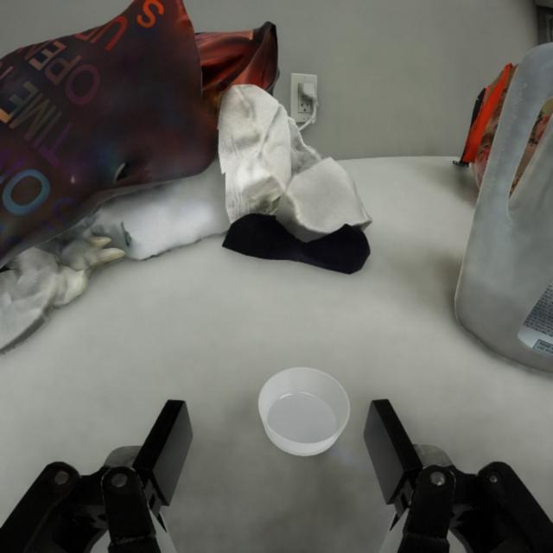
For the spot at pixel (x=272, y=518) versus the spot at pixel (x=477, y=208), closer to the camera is the spot at pixel (x=272, y=518).
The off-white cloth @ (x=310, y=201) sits 9.8 inches from the camera.
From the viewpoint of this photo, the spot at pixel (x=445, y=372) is 6.3 inches away.
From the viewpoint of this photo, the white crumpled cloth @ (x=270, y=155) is 9.1 inches away.
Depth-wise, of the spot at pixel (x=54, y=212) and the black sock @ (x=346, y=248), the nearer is the spot at pixel (x=54, y=212).
